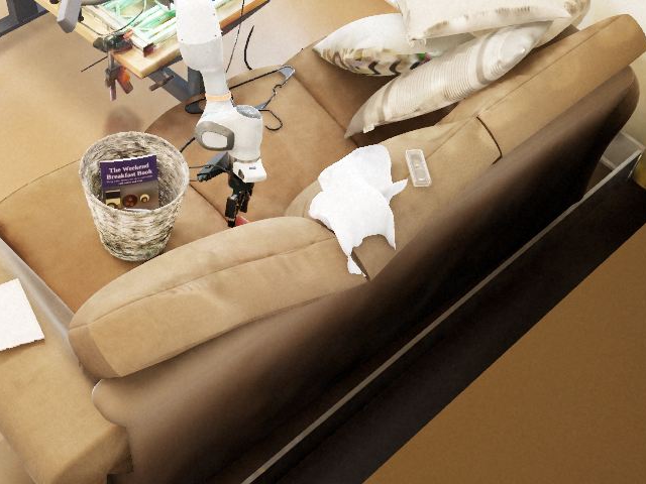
<question>The white cloth at column 367, row 178 — depth? Tell me briefly.</question>
<answer>Close to 2.18 metres.</answer>
<question>Quick one: depth of the grey striped pillow at column 440, row 80? Tell me briefly.</question>
<answer>About 2.61 metres.</answer>
<question>What is the true 3D distance from the grey wicker basket at column 118, row 235 to the white cloth at column 367, row 178? Tell me briefly.</question>
<answer>Straight line: 0.67 metres.</answer>
<question>What's the camera's distance to the couch at column 148, row 307? Tell me briefly.</question>
<answer>Roughly 1.83 metres from the viewpoint.</answer>
<question>Could you check if the surface at column 298, row 252 is closer to the camera than 4 metres?</question>
<answer>yes</answer>
<question>I'd like the distance from the camera to the surface at column 631, row 131. Tell me briefly.</question>
<answer>Estimated at 3.36 metres.</answer>
<question>As seen in the photo, which lies farther from the camera: the grey wicker basket at column 118, row 235 or the surface at column 136, row 344? Answer in a sentence.</question>
<answer>It's the grey wicker basket at column 118, row 235.</answer>
<question>the depth at the surface at column 516, row 67? Tell me briefly.</question>
<answer>2.60 metres or so.</answer>
